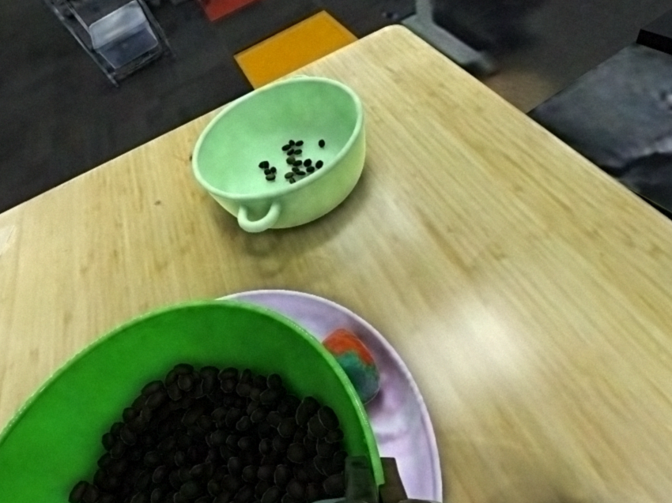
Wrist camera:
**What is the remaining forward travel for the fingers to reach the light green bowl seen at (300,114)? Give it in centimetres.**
25cm

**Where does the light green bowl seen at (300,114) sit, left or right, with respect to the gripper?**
left

